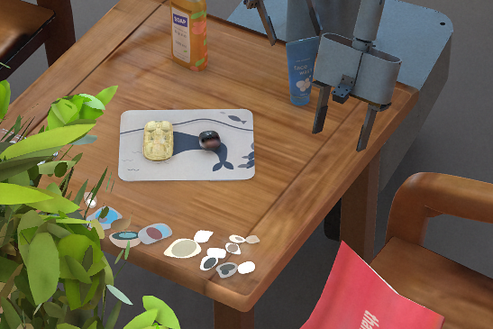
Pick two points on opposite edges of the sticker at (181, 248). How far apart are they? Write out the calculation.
Actual size ≈ 6.3 cm
Endpoints: (166, 248), (200, 248)
Apparent size = 200 - 166 = 34 px
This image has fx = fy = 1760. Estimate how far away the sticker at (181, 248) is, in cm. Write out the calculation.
Distance = focal length · actual size / apparent size = 1760 · 6.3 / 34 = 326.1 cm
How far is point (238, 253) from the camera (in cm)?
324.1
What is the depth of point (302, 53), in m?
3.48
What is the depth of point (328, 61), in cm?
322.4
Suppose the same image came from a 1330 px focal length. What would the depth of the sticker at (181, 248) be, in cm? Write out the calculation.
Distance = focal length · actual size / apparent size = 1330 · 6.3 / 34 = 246.4 cm
